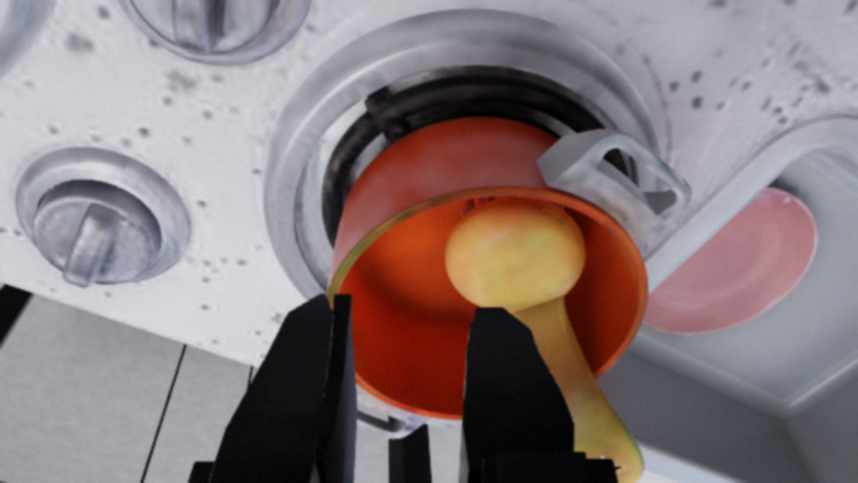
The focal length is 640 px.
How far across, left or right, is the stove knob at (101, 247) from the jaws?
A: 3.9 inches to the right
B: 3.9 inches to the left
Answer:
B
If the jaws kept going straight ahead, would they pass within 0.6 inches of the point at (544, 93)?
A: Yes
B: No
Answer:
B
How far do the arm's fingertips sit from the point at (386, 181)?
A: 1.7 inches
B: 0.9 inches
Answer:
A
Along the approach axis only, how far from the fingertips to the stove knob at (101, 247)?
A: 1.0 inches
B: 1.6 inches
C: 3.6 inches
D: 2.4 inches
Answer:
D
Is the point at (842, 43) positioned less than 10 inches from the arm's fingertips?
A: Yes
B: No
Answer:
A
